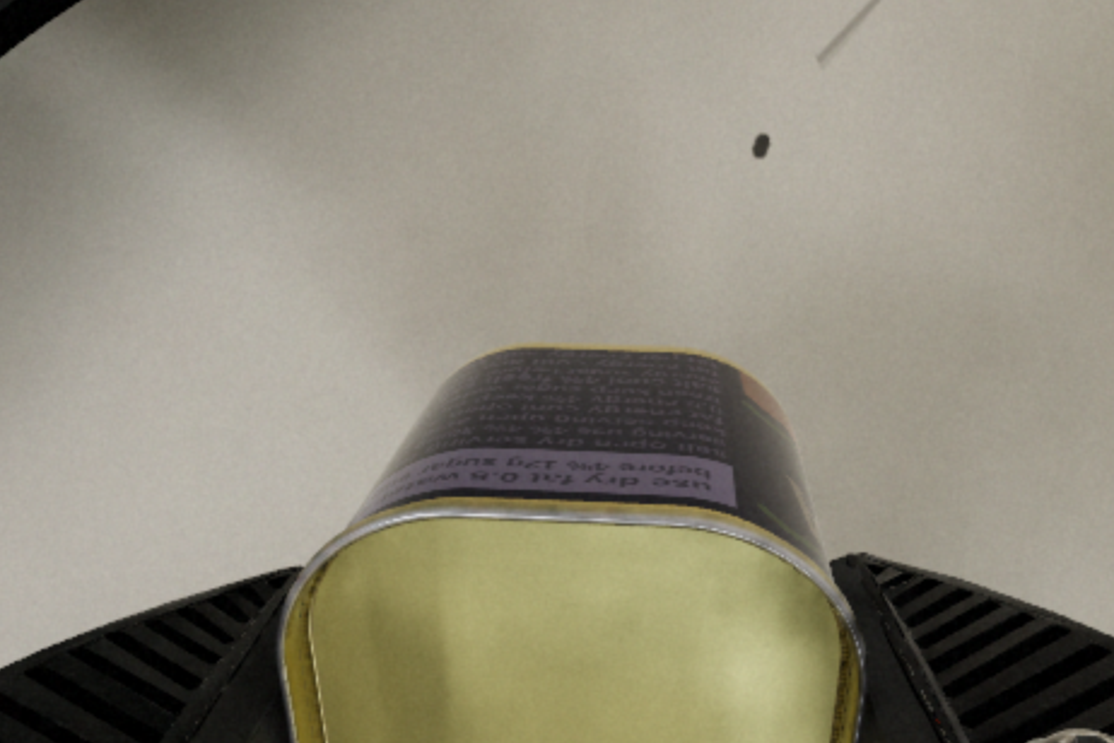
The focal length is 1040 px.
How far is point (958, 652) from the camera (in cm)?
11.0
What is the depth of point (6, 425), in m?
0.199
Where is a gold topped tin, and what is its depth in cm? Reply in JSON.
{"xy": [693, 703], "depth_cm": 10.2}
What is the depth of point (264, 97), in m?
0.201
